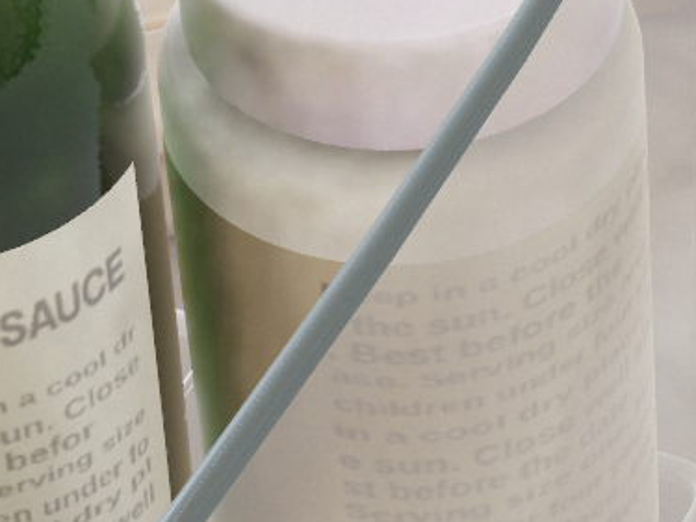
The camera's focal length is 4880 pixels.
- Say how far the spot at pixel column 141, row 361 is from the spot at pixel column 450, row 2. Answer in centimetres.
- Around 5.2 cm
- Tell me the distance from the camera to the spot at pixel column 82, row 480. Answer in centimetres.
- Around 51.3 cm
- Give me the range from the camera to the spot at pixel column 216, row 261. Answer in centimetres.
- Around 51.9 cm
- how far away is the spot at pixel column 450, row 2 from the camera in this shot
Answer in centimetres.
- Around 49.4 cm
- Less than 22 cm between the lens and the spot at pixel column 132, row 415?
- No
